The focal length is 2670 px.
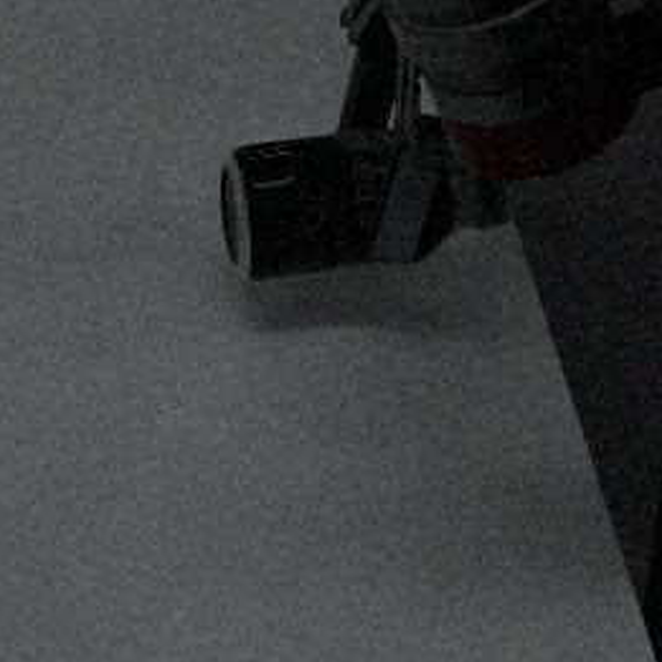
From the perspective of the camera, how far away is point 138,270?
4.313 feet

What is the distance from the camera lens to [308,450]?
3.961 ft

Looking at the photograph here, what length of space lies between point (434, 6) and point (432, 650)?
29.1 centimetres

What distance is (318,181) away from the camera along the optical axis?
4.070 feet

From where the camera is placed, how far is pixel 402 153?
121.1 centimetres

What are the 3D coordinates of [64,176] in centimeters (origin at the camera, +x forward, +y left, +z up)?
(138.0, 13.8, 8.0)

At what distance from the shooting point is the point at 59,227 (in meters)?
1.342

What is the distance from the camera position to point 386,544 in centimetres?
115.8

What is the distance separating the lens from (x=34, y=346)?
1.260m

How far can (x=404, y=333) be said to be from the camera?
128.3cm

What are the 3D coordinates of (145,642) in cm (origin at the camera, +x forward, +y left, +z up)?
(110.0, 7.6, -12.8)

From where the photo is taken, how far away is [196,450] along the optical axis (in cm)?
120.3

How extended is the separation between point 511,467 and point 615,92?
0.860 ft

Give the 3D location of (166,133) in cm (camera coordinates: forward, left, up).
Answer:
(141.8, 8.8, 10.5)
